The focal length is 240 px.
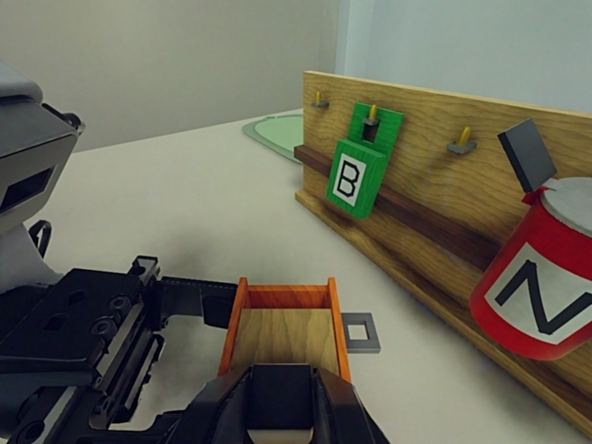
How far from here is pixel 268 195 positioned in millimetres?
347

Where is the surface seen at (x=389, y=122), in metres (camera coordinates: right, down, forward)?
(0.069, -0.073, 0.176)

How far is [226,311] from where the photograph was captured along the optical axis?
0.408 ft

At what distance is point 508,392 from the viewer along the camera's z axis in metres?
0.15

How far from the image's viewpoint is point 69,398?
75 millimetres

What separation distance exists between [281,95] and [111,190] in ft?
2.62

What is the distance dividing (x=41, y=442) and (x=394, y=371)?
0.17 m

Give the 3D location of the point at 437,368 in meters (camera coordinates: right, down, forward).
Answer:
(0.098, 0.101, 0.165)

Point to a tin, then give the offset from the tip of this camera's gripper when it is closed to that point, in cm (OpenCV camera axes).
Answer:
(509, 303), offset (9.7, -1.0, 3.3)

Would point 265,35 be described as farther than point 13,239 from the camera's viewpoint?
Yes

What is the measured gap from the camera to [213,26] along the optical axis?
734mm

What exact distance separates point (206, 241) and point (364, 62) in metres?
1.22

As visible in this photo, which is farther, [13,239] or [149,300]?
[149,300]

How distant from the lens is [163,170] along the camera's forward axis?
417 millimetres

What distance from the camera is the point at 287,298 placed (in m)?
0.11

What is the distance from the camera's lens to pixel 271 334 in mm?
87

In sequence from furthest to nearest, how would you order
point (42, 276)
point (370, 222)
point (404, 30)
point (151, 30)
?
point (404, 30), point (151, 30), point (370, 222), point (42, 276)

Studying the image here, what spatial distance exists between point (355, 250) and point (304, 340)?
181 millimetres
